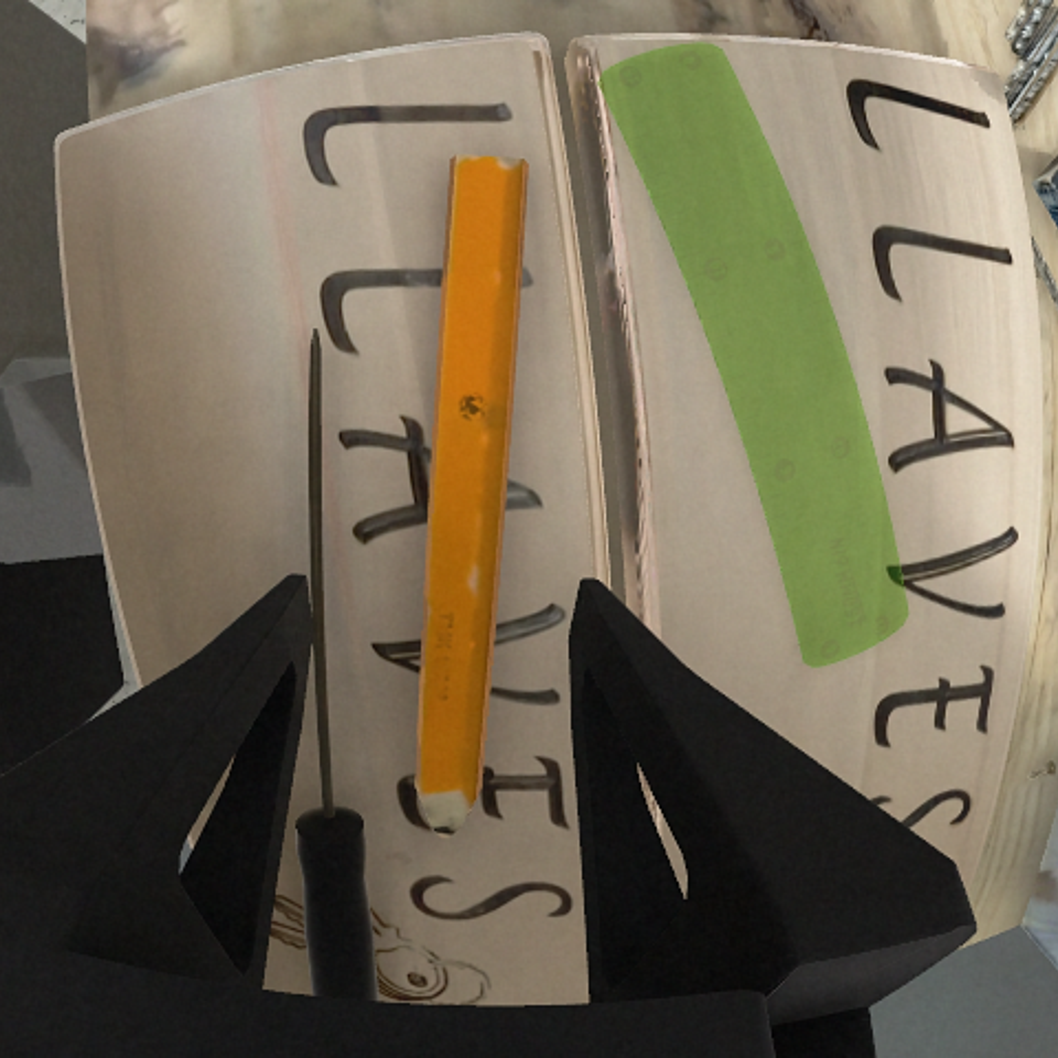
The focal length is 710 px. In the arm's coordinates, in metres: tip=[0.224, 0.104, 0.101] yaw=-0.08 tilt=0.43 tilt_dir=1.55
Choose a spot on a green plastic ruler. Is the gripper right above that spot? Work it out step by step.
Green plastic ruler: at (814, 494)
Going straight down, the gripper lands at: (448, 549)
Error right in the image ≈ 0.088 m
Error up in the image ≈ 0.016 m
Image right, in the arm's axes = (cos(yaw), sin(yaw)) = (cos(-0.08), sin(-0.08)) = (0.997, -0.080)
Image up, in the arm's axes = (-sin(yaw), cos(yaw)) = (0.080, 0.997)
Move = error right × image right + error up × image up = 0.088 × (0.997, -0.080) + 0.016 × (0.080, 0.997) = (0.089, 0.009) m
Target = tip + move = (0.224, 0.104) + (0.089, 0.009) = (0.313, 0.113) m
Distance to move = √(0.089² + 0.009²) = 0.089 m
Lined up (within 0.02 m)? 0.089 ≥ 0.02, so no
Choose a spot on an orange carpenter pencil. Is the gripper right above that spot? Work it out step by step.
Orange carpenter pencil: at (450, 796)
Going straight down, the gripper lands at: (448, 549)
Error right in the image ≈ 0.003 m
Error up in the image ≈ -0.064 m
Image right, in the arm's axes = (cos(yaw), sin(yaw)) = (cos(-0.08), sin(-0.08)) = (0.997, -0.080)
Image up, in the arm's axes = (-sin(yaw), cos(yaw)) = (0.080, 0.997)
Move = error right × image right + error up × image up = 0.003 × (0.997, -0.080) + (-0.064) × (0.080, 0.997) = (-0.002, -0.064) m
Target = tip + move = (0.224, 0.104) + (-0.002, -0.064) = (0.222, 0.040) m
Distance to move = √((-0.002)² + (-0.064)²) = 0.064 m
Lined up (within 0.02 m)? 0.064 ≥ 0.02, so no
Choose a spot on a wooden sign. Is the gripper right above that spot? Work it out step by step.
Wooden sign: at (873, 170)
Going straight down, the gripper lands at: (448, 549)
Error right in the image ≈ 0.100 m
Error up in the image ≈ 0.099 m
Image right, in the arm's axes = (cos(yaw), sin(yaw)) = (cos(-0.08), sin(-0.08)) = (0.997, -0.080)
Image up, in the arm's axes = (-sin(yaw), cos(yaw)) = (0.080, 0.997)
Move = error right × image right + error up × image up = 0.100 × (0.997, -0.080) + 0.099 × (0.080, 0.997) = (0.108, 0.091) m
Target = tip + move = (0.224, 0.104) + (0.108, 0.091) = (0.332, 0.195) m
Distance to move = √(0.108² + 0.091²) = 0.141 m
Lined up (within 0.02 m)? 0.141 ≥ 0.02, so no
